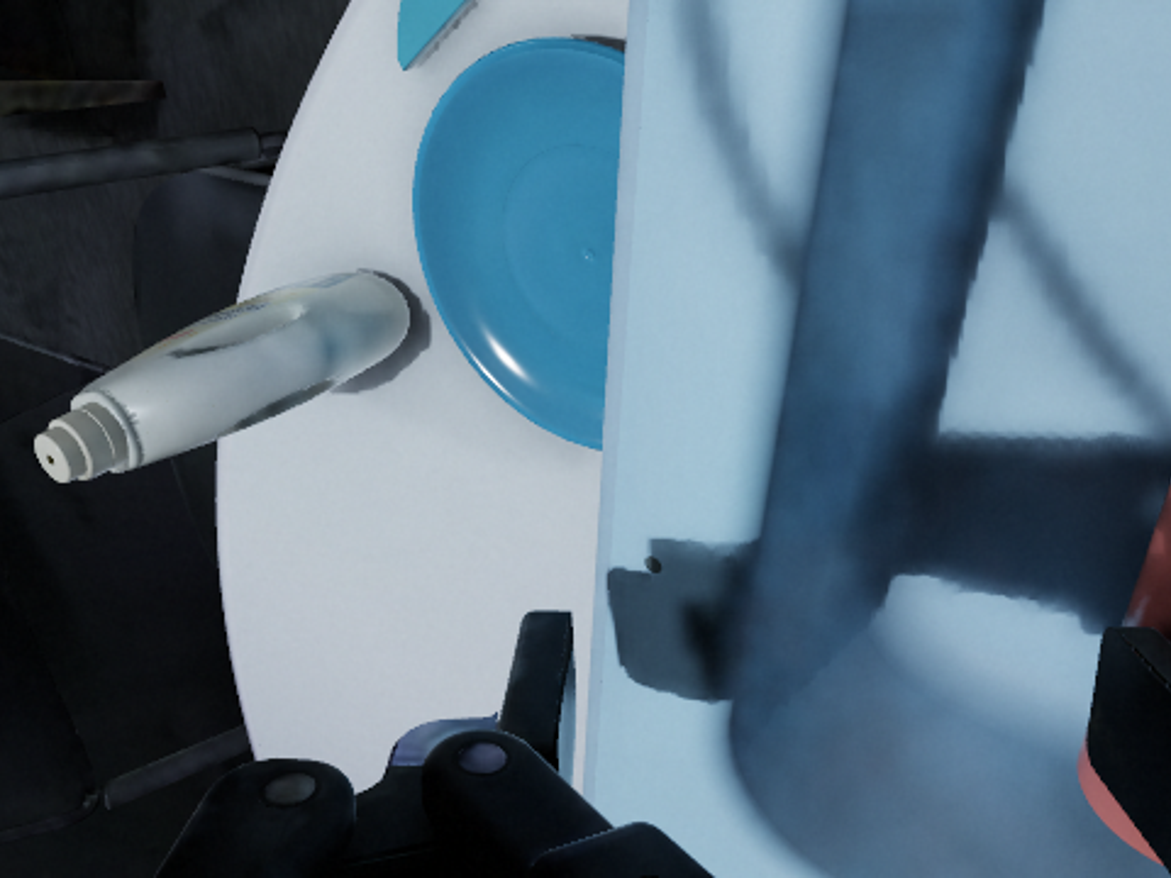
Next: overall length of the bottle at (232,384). roughly 97 millimeters
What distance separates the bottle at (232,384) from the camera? roughly 268 millimeters
